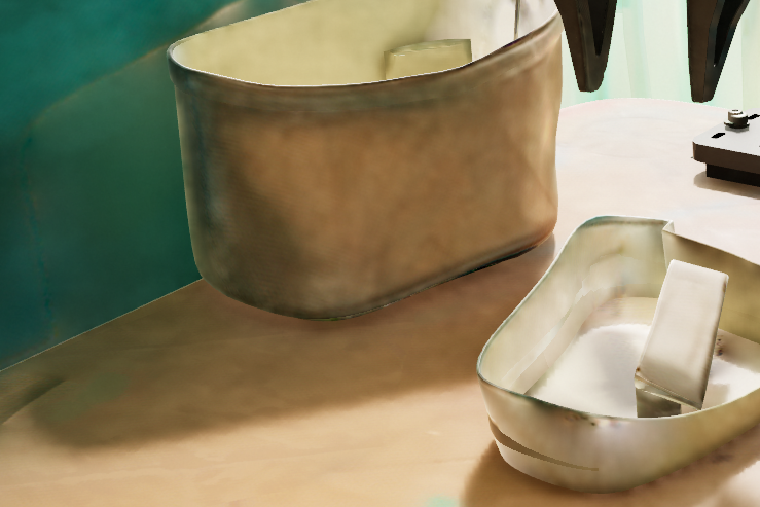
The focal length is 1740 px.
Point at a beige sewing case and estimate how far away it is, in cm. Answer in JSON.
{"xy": [387, 167], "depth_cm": 77.8}
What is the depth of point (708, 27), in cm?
68.6
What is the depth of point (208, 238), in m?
0.797
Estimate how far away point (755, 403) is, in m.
0.663
